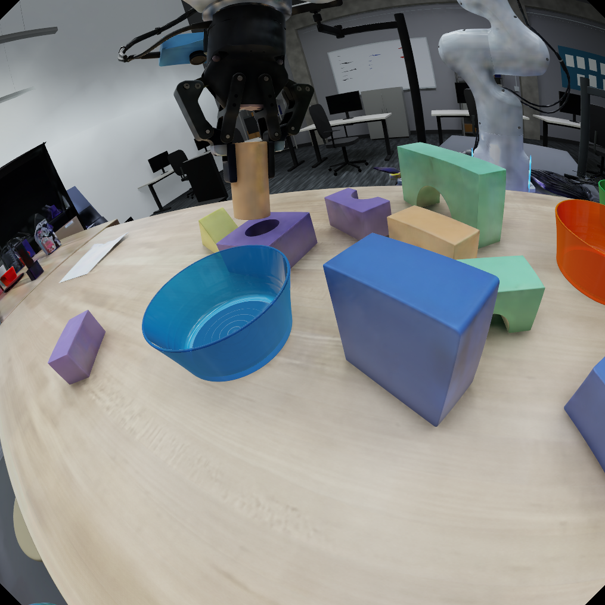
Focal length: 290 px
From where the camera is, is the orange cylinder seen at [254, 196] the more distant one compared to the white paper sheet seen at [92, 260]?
No
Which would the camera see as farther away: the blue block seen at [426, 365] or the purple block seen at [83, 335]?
The purple block
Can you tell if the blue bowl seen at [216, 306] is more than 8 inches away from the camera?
Yes
